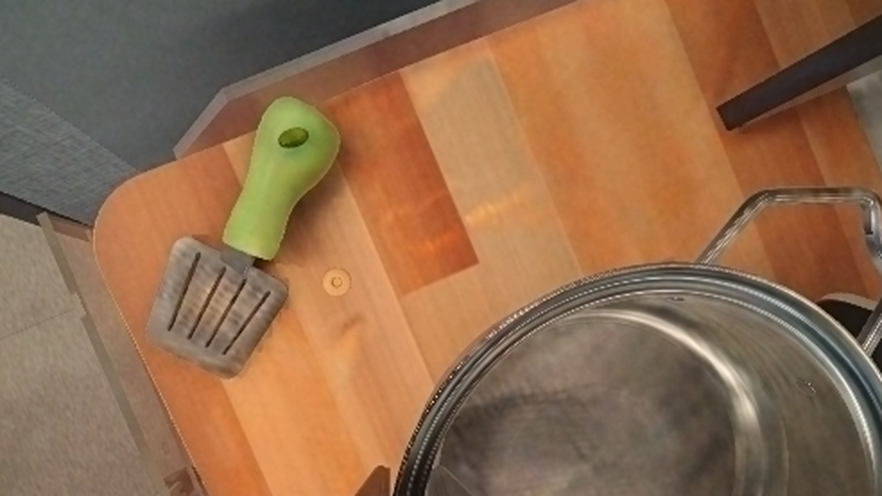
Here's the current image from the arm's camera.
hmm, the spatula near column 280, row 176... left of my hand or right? left
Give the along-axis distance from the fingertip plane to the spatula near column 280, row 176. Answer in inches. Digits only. 2.8
